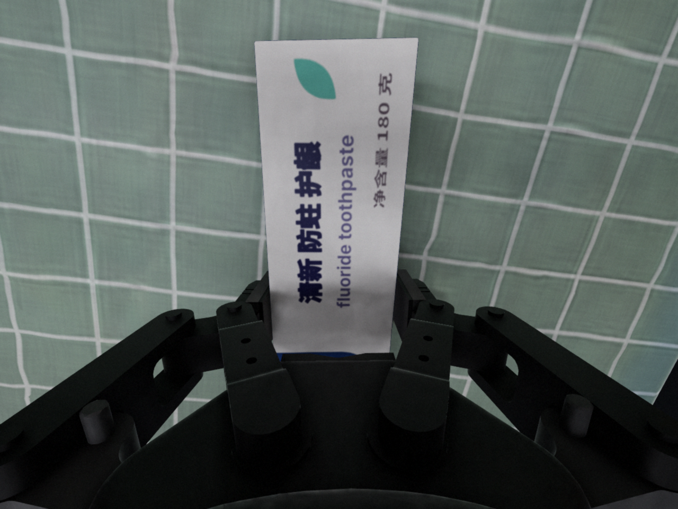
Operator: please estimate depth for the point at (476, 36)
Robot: 14.7 centimetres
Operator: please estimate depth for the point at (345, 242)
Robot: 11.8 centimetres
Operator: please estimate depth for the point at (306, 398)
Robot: 6.9 centimetres
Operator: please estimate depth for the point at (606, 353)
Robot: 20.4 centimetres
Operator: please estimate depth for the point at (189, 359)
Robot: 10.2 centimetres
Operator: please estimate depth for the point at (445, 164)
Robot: 16.4 centimetres
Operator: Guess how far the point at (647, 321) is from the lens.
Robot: 19.7 centimetres
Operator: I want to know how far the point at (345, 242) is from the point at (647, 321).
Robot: 21.4 centimetres
